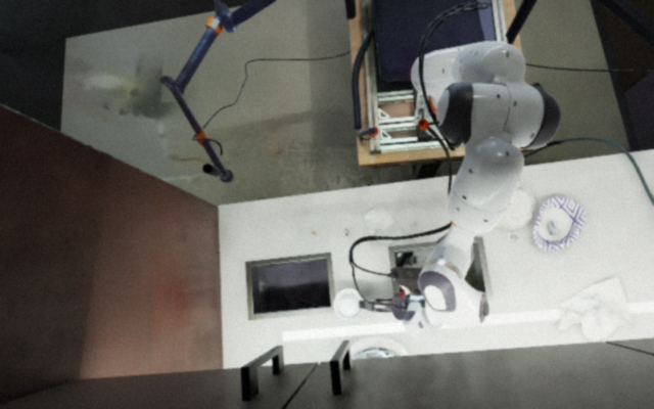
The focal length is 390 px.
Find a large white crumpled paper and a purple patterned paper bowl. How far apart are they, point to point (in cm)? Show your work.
Large white crumpled paper: at (601, 303), depth: about 110.7 cm
Purple patterned paper bowl: at (567, 212), depth: about 116.6 cm
Difference in the image plane: about 26.6 cm
Depth difference = 116.6 - 110.7 = 5.9 cm
Total distance = sqrt(difference in the image plane^2 + depth difference^2) = sqrt(26.6^2 + 5.9^2) = 27.2 cm
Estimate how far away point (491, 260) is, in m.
1.17
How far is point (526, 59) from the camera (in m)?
2.17
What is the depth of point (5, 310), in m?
0.55
